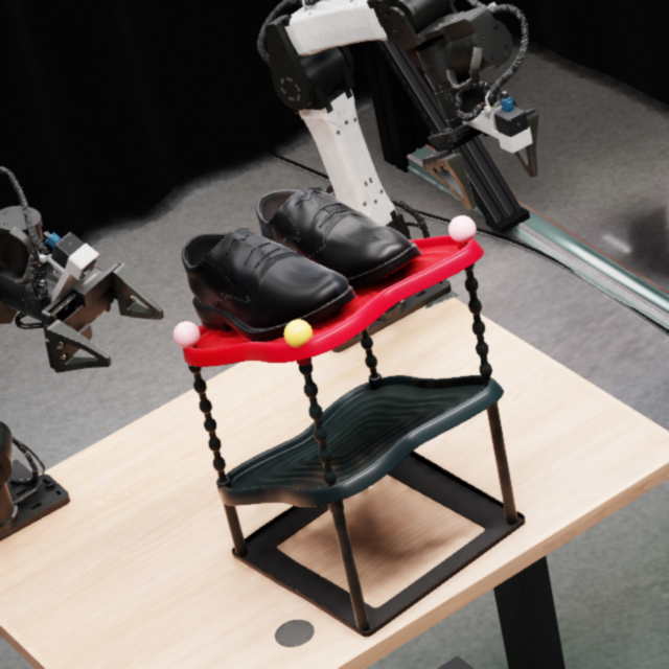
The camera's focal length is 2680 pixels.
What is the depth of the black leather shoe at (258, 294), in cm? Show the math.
Real size ≈ 11.0 cm
Opposite edges: (240, 333), (282, 245)
Size in the image = √((282 − 240)² + (333 − 245)²) = 98 px
Depth = focal length × real size / size in the image = 2680 × 11.0 / 98 = 300.8 cm
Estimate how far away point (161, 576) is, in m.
3.296
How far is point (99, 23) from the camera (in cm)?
502.2
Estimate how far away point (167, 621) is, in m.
3.224
